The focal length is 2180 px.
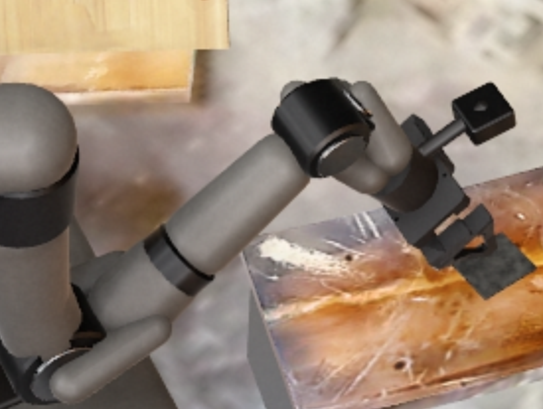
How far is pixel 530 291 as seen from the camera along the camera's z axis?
6.621 ft

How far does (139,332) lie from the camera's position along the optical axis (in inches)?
69.94

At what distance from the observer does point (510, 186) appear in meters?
2.097

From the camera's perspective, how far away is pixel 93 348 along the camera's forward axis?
69.80 inches

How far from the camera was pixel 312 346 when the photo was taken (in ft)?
6.534

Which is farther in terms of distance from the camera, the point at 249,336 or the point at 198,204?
the point at 249,336

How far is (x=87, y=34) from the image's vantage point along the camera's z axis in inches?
97.11

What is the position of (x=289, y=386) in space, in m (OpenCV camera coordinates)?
(0.016, 0.163, 1.966)

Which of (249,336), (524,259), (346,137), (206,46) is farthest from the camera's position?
(206,46)

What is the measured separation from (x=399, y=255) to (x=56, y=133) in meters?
0.569

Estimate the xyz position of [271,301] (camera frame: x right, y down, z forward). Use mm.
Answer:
(0, 90, 2026)

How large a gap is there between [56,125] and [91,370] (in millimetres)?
276

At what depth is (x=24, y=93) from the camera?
1.568m

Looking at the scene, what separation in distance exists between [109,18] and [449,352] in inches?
26.89

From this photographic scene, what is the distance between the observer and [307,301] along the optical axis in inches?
79.69

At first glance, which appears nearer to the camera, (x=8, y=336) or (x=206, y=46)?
(x=8, y=336)

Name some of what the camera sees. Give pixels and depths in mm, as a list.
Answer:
- small stained furniture [340,301]: 2022 mm

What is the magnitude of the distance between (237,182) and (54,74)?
29.31 inches
